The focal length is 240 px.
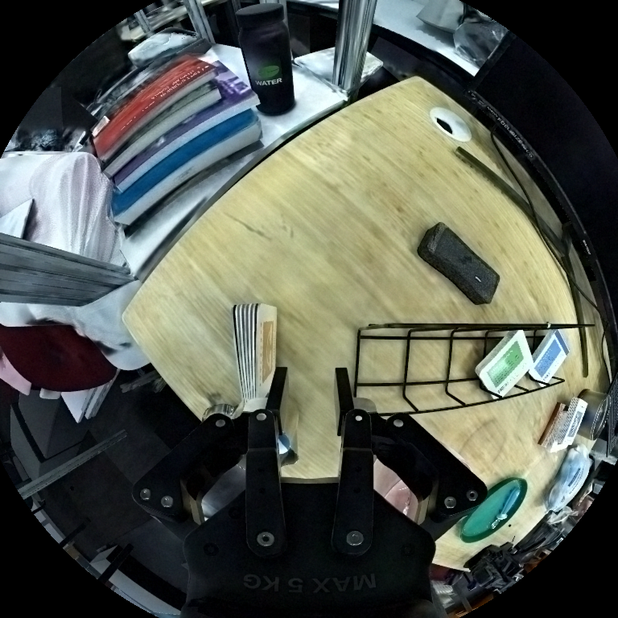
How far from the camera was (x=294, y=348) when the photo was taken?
0.285 meters

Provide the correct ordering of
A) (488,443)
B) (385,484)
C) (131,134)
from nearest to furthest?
(385,484) < (131,134) < (488,443)

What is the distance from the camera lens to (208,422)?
0.302 feet

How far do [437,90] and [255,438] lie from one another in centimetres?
64.0

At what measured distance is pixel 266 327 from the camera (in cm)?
22.1

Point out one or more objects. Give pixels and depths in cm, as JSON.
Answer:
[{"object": "dark grey eraser", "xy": [439, 246], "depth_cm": 25.7}, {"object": "black wire rack", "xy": [454, 326], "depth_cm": 17.5}, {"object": "black bottle", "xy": [262, 52], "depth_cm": 19.8}, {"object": "thick book", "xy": [182, 172], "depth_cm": 30.0}]

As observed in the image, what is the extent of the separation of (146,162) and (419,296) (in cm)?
46.6

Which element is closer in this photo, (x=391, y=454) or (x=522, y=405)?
(x=391, y=454)

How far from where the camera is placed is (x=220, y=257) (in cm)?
29.0

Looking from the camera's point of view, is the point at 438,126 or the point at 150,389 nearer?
the point at 438,126

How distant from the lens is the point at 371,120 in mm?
295

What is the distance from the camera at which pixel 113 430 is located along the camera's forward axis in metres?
1.029

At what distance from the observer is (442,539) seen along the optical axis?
26.8cm

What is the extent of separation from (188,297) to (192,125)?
27.9cm

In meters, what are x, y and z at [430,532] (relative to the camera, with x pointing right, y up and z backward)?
(0.043, -0.079, -0.049)

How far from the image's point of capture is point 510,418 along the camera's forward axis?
0.277 meters

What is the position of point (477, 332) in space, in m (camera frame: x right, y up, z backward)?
(0.245, -0.035, -0.283)

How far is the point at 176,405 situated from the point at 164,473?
1.239m
